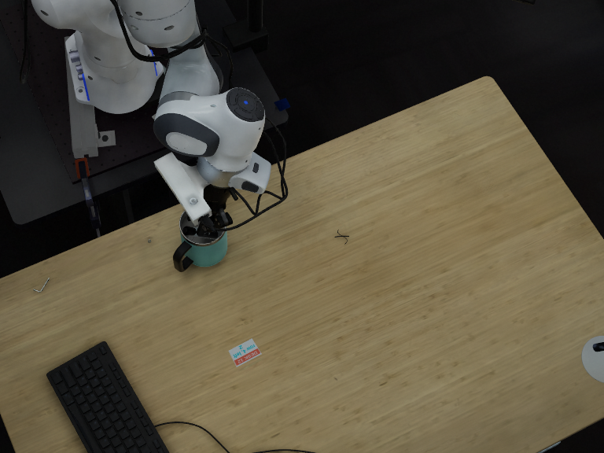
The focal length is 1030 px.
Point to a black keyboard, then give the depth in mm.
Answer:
[108,411], 1885 mm

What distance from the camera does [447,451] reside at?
190.5cm

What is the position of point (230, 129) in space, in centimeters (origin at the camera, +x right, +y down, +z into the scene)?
(-11.8, -15.9, 168.5)

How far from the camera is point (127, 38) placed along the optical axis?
1.52 meters

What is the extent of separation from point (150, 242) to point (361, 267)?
425 millimetres

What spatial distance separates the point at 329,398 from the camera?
193.9 centimetres

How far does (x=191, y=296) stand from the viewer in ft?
6.62

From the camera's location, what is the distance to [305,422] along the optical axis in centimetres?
191.6

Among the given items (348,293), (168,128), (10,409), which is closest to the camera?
(168,128)

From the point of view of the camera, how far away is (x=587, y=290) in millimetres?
2060

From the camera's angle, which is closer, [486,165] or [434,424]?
[434,424]

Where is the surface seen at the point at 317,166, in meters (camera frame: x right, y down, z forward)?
(0.032, -0.126, 2.157)

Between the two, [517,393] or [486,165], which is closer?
[517,393]

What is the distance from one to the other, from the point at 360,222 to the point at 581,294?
465 millimetres

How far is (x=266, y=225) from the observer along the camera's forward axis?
6.861 feet

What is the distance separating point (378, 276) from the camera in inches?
80.83

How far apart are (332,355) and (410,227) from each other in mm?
322

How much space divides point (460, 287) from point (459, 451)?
331 millimetres
